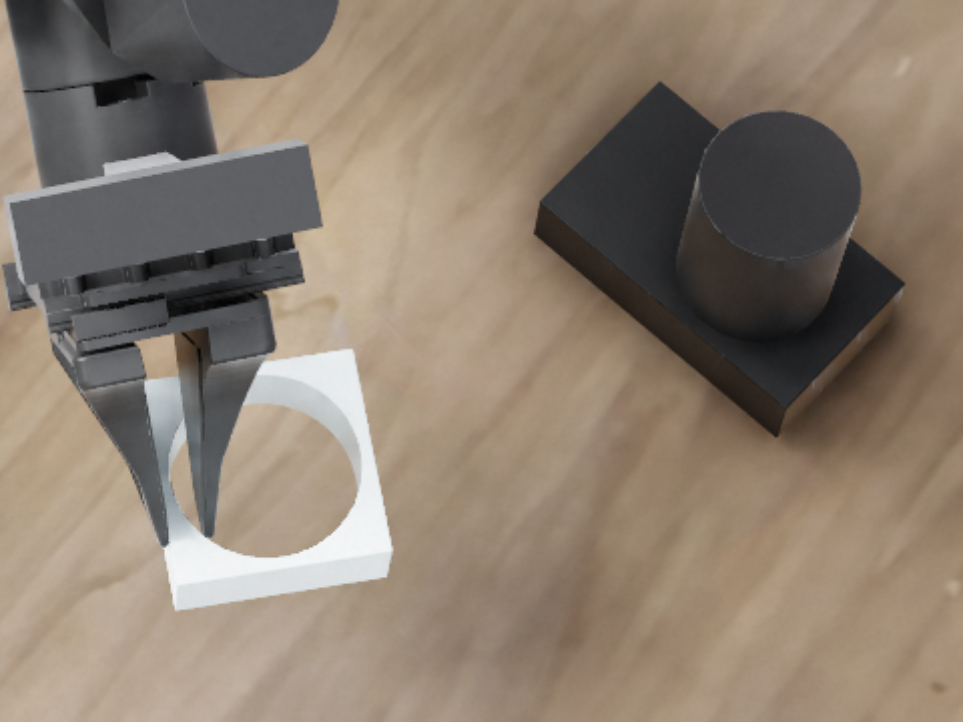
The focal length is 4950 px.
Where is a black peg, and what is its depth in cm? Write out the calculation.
Position in the image: (735, 221)
Opposite edges: (616, 126), (870, 340)
Apparent size = sqrt((870 - 616)^2 + (340 - 126)^2) = 332 px
True size: about 11.9 cm
Distance = focal length * true size / apparent size = 4950 * 11.9 / 332 = 177.4 cm
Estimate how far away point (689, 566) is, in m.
1.741
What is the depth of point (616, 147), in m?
1.769
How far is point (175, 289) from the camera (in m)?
1.510
